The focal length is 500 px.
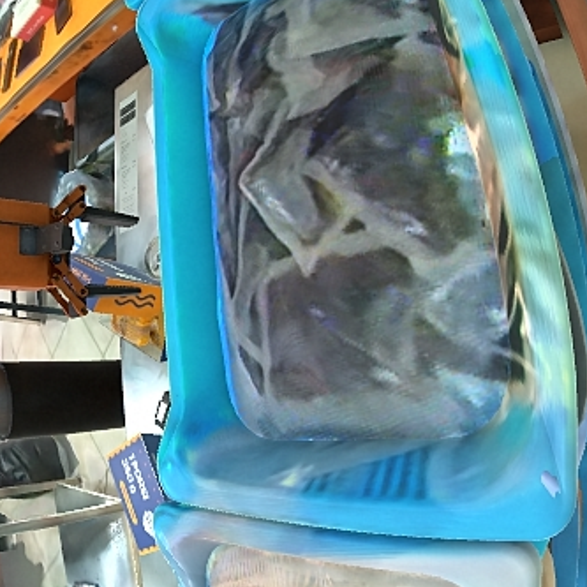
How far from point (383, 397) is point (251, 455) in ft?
0.237

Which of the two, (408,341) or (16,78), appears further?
(16,78)

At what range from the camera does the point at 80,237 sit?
4.713 feet

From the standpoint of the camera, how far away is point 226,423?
24.9 cm

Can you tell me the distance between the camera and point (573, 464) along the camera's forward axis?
0.131 metres

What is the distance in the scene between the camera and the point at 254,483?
0.206 meters

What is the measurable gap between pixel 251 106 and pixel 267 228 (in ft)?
0.229

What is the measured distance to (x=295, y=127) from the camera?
0.762 feet

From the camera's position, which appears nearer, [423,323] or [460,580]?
[460,580]

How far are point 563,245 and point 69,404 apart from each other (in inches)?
34.94

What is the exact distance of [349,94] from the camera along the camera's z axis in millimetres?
213

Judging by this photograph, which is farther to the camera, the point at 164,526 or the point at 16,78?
the point at 16,78

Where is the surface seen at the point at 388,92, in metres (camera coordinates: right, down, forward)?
(0.043, -0.087, 0.203)

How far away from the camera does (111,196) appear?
1469 millimetres

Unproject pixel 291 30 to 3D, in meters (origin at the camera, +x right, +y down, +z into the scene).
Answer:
(0.002, -0.137, 0.237)

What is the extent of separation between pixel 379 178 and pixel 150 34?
18.1 cm

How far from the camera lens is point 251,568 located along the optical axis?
8.62 inches
